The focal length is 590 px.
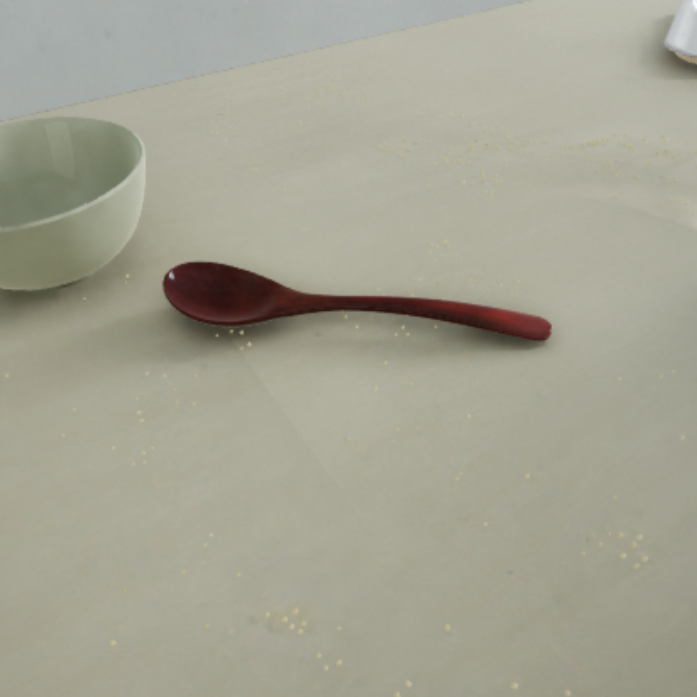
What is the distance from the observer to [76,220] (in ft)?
0.834

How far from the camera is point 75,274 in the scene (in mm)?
280

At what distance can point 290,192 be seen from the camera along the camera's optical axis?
14.89 inches

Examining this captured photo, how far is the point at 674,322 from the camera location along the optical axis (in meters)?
0.289

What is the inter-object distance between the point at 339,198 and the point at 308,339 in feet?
0.431

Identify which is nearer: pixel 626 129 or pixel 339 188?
pixel 339 188

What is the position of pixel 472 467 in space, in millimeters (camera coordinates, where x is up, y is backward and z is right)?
(-45, -224, 45)

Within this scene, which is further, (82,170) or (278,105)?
(278,105)

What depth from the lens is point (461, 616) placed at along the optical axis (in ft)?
0.597

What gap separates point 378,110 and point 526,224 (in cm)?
18.5

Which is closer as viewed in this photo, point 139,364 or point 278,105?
point 139,364

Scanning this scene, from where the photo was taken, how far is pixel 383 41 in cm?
60.1

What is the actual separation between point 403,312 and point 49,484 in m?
0.164

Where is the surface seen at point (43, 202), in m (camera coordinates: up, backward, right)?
(0.086, -0.336, -0.181)

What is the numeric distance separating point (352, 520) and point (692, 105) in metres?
0.439

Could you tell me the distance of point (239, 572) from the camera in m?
0.189

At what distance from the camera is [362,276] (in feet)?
1.024
